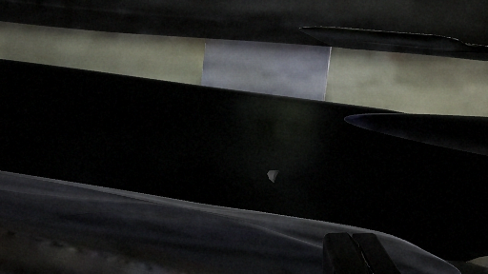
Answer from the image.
- Tell me which way, left or right, the TCP should go for the surface at column 473, row 223.
= right
- In the wrist cam view, is the surface at column 317, row 34 up or down from where the gripper points, and by how much (mm)?
= 58 up
- How far must the end effector move forward until its tips are level with the surface at column 317, row 34 (mm)?
= 244
